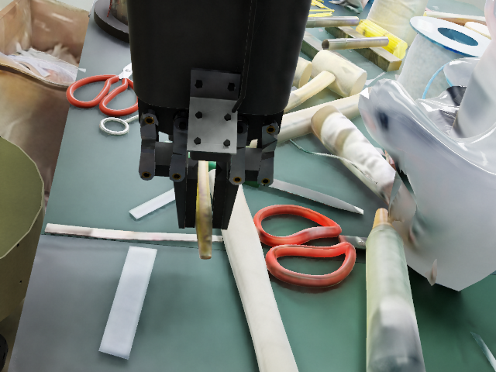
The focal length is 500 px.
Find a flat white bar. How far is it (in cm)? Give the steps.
Pixel: (246, 245)
Edge pixels: (237, 287), (268, 278)
Span in the image = sqrt((268 - 237)**2 + (287 - 278)**2) = 32 px
Actual span ~ 2.8 cm
Distance from the camera = focal length * actual span / span in the image = 500 * 2.8 / 32 = 43.8 cm
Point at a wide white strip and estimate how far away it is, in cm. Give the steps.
Pixel: (132, 306)
Edge pixels: (114, 296), (142, 304)
Span in the image = sqrt((142 - 114)**2 + (304 - 296)**2) = 29 px
Actual span ~ 2.2 cm
Distance from the camera = focal length * actual span / span in the image = 500 * 2.2 / 29 = 37.9 cm
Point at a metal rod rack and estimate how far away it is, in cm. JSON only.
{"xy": [376, 55], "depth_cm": 98.9}
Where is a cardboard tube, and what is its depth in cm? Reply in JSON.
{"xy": [328, 123], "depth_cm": 65.8}
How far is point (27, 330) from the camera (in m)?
0.359
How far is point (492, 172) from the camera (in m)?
0.405
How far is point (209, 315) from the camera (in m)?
0.411
